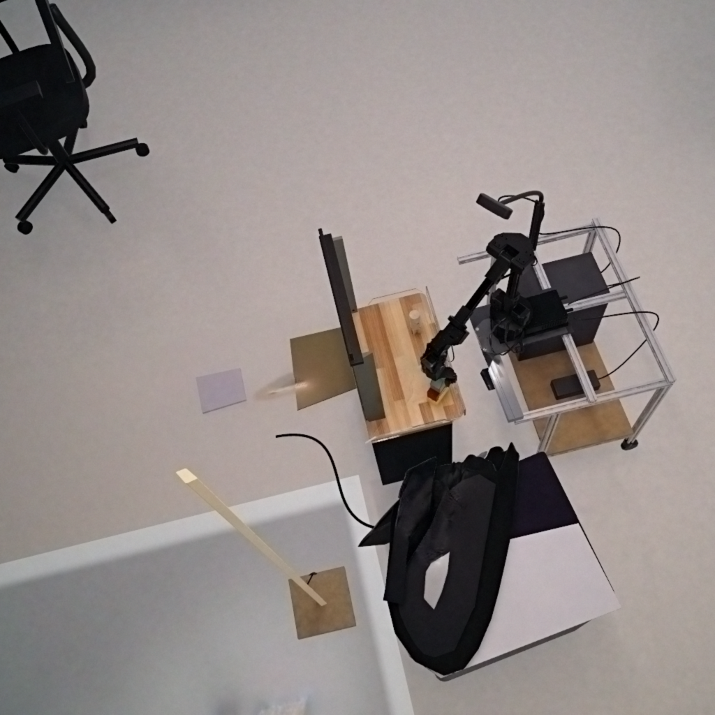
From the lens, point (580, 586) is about 6 feet away.
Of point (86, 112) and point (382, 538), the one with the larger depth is point (86, 112).
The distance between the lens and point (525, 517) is 6 feet.
